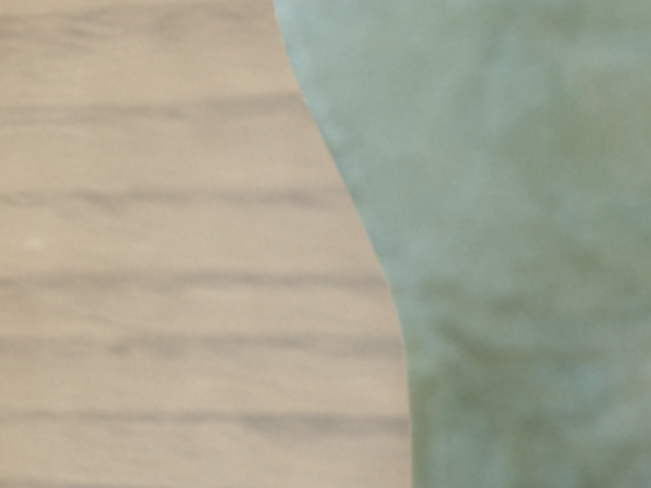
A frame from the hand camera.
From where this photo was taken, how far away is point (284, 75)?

0.16 meters

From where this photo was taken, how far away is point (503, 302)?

0.08 meters

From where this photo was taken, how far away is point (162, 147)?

0.17 meters

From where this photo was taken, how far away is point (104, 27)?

0.17 meters

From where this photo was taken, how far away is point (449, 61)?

0.08 meters

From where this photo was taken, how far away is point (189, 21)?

0.17 meters

